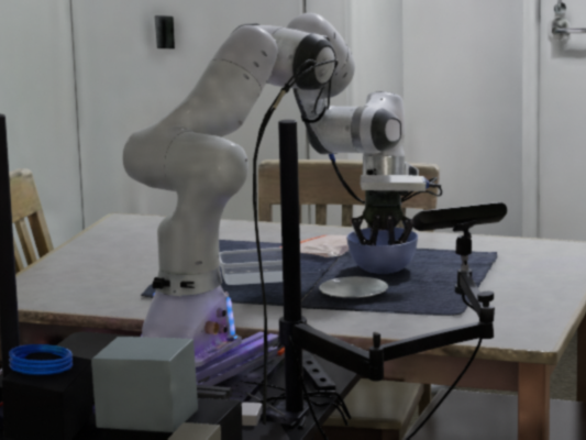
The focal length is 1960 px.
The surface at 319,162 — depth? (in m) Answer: 4.57
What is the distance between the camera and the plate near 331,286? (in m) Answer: 4.01
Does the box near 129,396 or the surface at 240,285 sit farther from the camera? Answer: surface at 240,285
